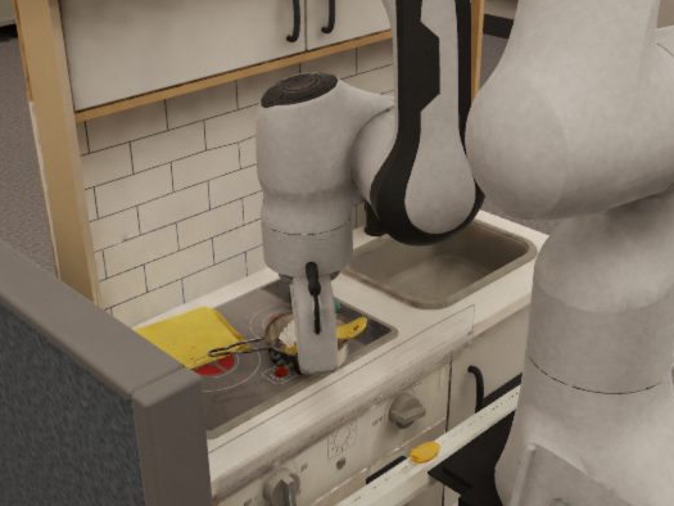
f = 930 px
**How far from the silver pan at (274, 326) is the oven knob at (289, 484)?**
About 19.1 cm.

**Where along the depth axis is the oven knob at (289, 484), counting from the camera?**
About 91.5 cm.

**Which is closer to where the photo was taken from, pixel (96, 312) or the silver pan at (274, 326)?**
Pixel (96, 312).

